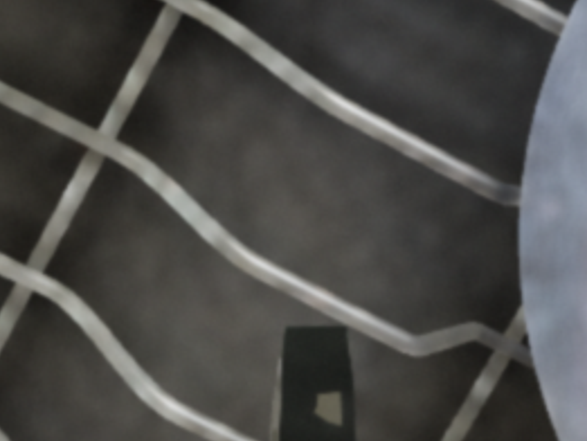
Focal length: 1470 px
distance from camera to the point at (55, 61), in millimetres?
299mm.
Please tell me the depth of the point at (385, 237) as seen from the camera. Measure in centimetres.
31.6cm.
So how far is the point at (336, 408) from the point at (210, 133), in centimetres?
16.6cm.
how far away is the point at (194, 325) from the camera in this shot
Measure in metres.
0.318m.
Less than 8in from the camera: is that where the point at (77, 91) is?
No.
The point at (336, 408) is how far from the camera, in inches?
5.7in.
